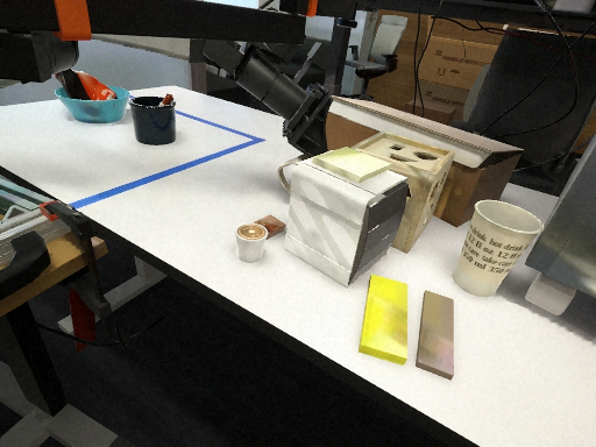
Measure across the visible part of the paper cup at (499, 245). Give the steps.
Actual span ~ 13.6 cm
Endpoints: (483, 296), (513, 204)
Span in pixels = sqrt((513 - 483)**2 + (296 - 204)**2) = 97 px
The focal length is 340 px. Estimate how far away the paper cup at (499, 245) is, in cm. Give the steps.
Distance from the camera = focal length * actual span / span in pixels = 340 * 13.6 / 97 = 47.7 cm
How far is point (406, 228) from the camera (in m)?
0.541
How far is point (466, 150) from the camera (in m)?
0.596
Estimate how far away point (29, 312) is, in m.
0.736
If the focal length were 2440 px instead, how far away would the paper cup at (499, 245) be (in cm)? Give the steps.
Distance from the camera = focal length * actual span / span in pixels = 2440 * 13.6 / 97 = 342.1 cm
